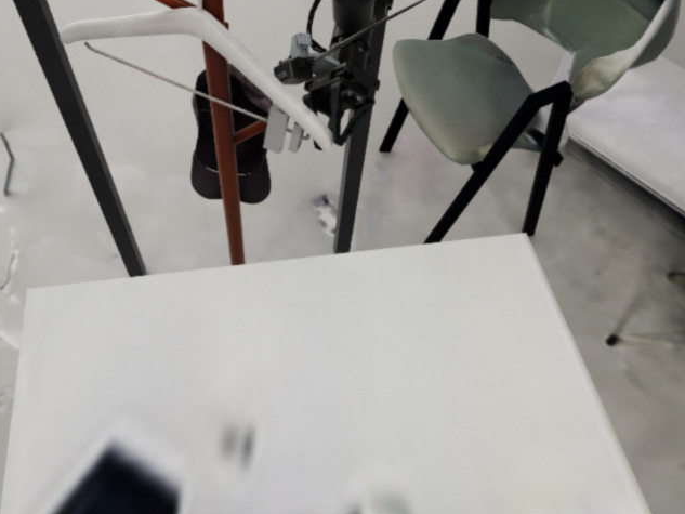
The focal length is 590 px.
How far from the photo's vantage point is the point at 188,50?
7.695 feet

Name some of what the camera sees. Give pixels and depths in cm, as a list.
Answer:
- brown wooden coat rack (227, 140): 95.5 cm
- green chair (473, 119): 157.7 cm
- white clothes hanger (240, 60): 77.7 cm

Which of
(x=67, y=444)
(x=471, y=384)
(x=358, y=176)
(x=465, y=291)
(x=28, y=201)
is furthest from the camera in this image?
(x=28, y=201)

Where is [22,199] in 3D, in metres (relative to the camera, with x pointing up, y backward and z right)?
(0.189, -1.866, -1.055)

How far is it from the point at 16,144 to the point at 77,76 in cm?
39.1

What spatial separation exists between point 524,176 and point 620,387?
78.0 centimetres

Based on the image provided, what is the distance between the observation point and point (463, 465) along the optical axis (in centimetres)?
77.2

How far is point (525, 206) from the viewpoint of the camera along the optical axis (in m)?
2.02

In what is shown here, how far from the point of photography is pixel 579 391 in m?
0.84

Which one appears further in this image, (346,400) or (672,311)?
(672,311)

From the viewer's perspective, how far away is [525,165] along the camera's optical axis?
2.12 metres

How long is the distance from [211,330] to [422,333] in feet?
1.02

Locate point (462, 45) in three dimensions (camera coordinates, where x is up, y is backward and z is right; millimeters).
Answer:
(609, -1728, 344)

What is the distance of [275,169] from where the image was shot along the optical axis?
2.02 meters

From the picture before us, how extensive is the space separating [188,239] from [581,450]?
4.422 ft

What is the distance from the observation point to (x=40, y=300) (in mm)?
853

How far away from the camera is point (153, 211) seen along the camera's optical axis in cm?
188.2

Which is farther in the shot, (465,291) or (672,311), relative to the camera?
(672,311)
